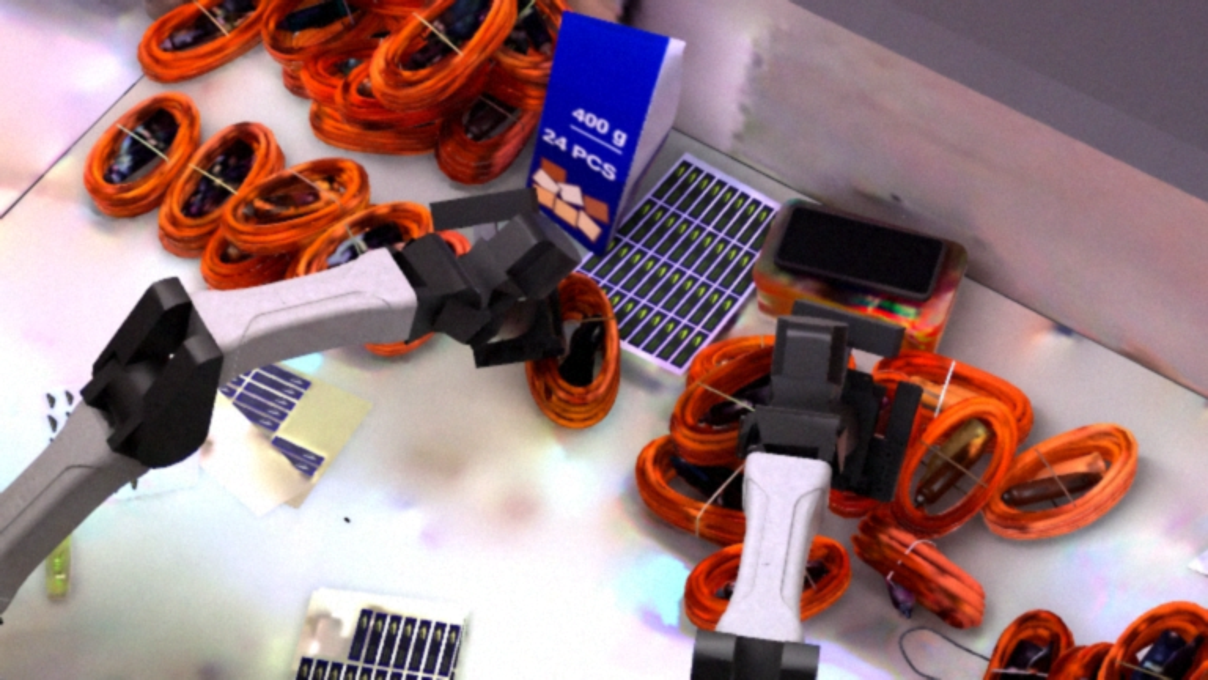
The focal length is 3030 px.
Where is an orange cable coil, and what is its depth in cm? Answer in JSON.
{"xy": [595, 331], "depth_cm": 273.3}
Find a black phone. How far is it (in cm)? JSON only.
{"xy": [902, 269], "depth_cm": 272.9}
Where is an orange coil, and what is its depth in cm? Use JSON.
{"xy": [298, 184], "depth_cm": 282.2}
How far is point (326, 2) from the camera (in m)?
2.928
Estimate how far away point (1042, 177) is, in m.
2.652
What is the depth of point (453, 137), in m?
2.849
